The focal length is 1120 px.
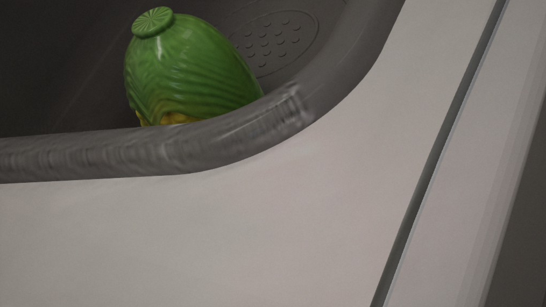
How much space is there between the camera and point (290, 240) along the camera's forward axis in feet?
0.73

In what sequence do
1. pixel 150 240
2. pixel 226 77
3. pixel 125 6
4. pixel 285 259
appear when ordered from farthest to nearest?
1. pixel 125 6
2. pixel 226 77
3. pixel 150 240
4. pixel 285 259

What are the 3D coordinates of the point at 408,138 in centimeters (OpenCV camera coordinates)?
(2.8, -0.3, 23.4)

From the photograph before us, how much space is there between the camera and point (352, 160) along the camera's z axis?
235 mm

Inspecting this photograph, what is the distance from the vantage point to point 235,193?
0.797 ft

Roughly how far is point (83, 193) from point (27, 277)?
26 millimetres

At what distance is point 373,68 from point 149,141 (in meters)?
0.05

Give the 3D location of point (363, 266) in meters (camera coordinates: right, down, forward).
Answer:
(0.017, 0.021, 0.210)

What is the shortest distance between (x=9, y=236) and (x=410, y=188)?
0.10 meters

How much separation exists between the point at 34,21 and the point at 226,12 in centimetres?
7.1

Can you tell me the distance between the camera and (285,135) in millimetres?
250

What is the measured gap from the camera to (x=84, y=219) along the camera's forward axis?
258 mm

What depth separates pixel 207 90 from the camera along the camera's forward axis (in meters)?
0.33

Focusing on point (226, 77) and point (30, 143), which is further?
point (226, 77)

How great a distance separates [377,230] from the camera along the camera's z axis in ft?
0.71

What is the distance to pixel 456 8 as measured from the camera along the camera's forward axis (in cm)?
26.3

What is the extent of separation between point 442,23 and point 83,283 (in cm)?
10.1

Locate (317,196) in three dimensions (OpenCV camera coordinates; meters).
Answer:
(0.009, 0.009, 0.231)

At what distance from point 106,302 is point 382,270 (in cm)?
6.1

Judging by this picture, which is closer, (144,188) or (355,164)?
(355,164)

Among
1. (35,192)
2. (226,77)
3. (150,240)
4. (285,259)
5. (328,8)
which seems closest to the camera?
(285,259)

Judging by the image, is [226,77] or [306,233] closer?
[306,233]

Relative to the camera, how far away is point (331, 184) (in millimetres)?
232
